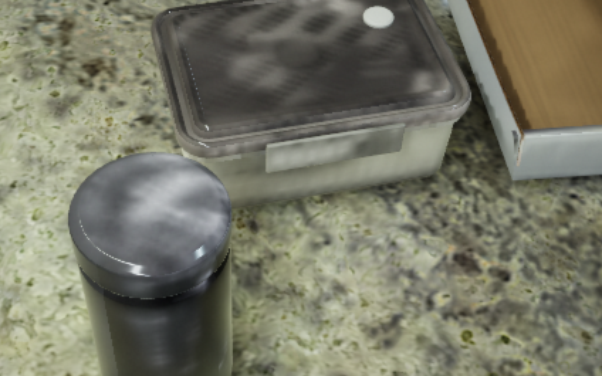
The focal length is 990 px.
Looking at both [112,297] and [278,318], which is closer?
[112,297]

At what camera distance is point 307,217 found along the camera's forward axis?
0.570 meters

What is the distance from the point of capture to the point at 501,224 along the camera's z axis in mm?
574

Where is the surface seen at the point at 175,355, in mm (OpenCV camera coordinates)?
(-55, 73, 431)

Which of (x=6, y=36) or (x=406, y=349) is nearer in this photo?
(x=406, y=349)

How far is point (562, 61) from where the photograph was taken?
662 mm

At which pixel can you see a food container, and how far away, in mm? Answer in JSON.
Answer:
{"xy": [266, 65], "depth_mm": 551}

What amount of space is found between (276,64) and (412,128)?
83mm

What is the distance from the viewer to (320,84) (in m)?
0.543

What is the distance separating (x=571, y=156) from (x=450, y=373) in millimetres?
159

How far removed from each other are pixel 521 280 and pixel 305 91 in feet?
0.518

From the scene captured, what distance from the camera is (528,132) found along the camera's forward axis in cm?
57.0

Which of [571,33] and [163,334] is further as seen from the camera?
[571,33]

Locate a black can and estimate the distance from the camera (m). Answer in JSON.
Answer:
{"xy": [137, 244], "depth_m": 0.390}

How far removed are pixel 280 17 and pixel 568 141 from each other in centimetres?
18.1

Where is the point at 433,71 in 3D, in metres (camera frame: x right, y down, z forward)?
(0.074, -0.065, 0.554)

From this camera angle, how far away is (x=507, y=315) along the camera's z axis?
533mm

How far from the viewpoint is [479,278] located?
0.548 meters

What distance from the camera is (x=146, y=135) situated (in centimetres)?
60.7
